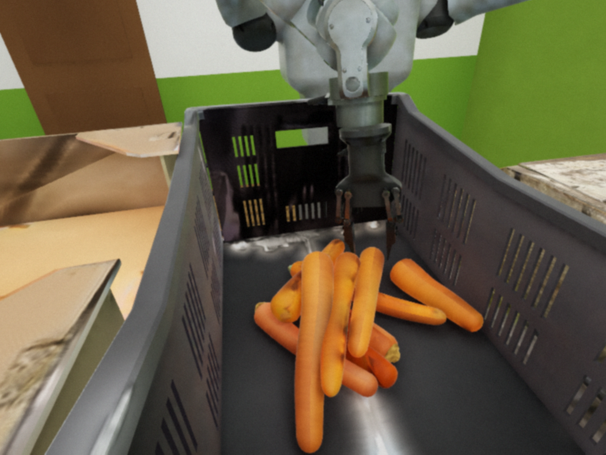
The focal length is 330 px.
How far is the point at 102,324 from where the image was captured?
0.186 metres

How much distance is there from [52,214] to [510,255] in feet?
2.114

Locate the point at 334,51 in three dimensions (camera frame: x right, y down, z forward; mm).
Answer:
(37, -208, 395)

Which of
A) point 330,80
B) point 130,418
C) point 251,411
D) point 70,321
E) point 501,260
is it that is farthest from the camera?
point 330,80

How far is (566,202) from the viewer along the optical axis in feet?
1.238

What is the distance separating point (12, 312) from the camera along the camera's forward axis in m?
0.168

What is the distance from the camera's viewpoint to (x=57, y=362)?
13.9cm

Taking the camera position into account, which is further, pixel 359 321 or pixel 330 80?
pixel 330 80

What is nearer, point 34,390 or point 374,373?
point 34,390

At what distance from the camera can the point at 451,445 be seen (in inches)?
12.71

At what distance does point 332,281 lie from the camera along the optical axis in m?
0.417

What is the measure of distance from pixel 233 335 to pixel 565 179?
46.6 cm

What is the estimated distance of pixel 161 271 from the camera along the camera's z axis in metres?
0.215

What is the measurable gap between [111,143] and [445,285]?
507 millimetres

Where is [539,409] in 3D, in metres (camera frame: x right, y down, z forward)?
(0.247, 0.189, 0.347)

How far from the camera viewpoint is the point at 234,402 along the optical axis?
370 millimetres

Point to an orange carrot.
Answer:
(365, 303)

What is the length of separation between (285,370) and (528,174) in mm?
393
